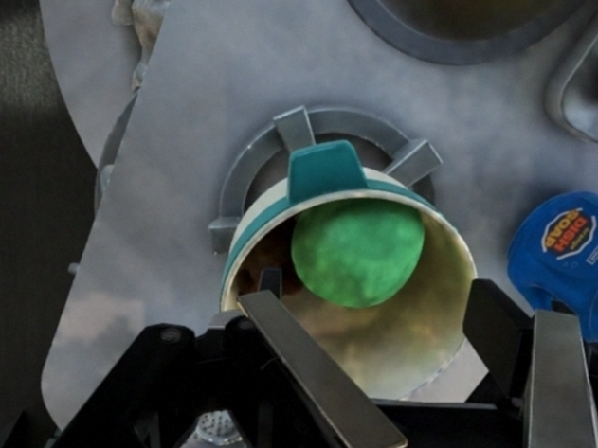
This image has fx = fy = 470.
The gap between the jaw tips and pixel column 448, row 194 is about 150 mm.
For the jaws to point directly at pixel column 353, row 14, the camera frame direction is up.
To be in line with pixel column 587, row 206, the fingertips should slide 137 mm to the right.
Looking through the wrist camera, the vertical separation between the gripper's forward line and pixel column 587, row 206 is 3 mm up.
